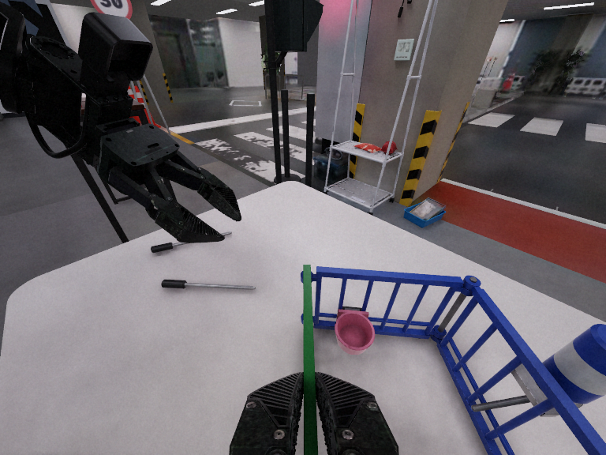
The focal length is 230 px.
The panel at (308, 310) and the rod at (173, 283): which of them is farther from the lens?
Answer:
Given the panel at (308, 310) and the rod at (173, 283), the farther one from the lens is the rod.
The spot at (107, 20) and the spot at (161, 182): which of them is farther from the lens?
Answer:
Given the spot at (107, 20) and the spot at (161, 182), the farther one from the lens is the spot at (161, 182).
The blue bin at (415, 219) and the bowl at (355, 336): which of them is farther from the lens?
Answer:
Given the blue bin at (415, 219) and the bowl at (355, 336), the farther one from the lens is the blue bin.
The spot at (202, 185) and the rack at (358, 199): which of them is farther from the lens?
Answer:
Given the spot at (202, 185) and the rack at (358, 199), the farther one from the lens is the rack at (358, 199).
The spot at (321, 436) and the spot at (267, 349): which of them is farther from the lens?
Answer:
Given the spot at (321, 436) and the spot at (267, 349), the farther one from the lens is the spot at (267, 349).
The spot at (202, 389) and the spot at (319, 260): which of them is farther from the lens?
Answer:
Given the spot at (202, 389) and the spot at (319, 260), the farther one from the lens is the spot at (319, 260).
